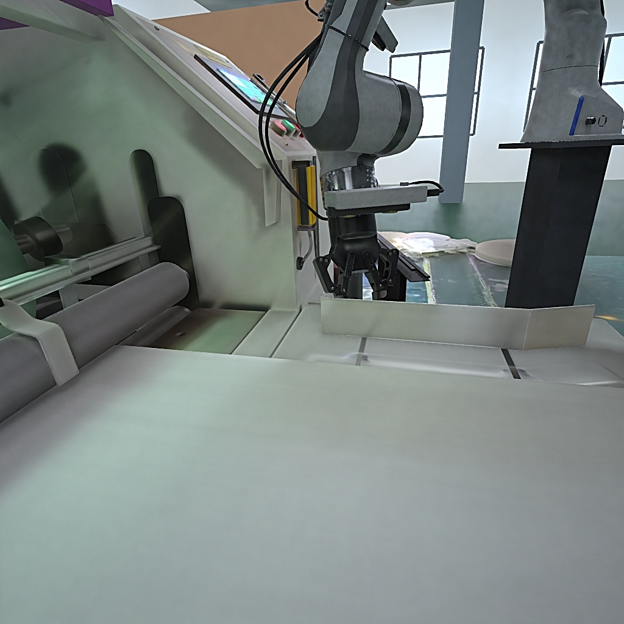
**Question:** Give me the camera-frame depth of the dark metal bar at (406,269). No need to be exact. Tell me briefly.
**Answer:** Approximately 126 centimeters.

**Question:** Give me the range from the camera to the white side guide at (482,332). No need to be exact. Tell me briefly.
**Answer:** About 55 centimeters.

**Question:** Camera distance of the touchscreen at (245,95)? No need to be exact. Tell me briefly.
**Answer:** Maybe 70 centimeters.

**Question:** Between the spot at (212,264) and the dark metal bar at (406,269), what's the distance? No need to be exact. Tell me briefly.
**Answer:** I get 74 centimeters.

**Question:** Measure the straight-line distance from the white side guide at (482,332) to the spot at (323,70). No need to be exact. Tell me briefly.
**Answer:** The distance is about 40 centimeters.

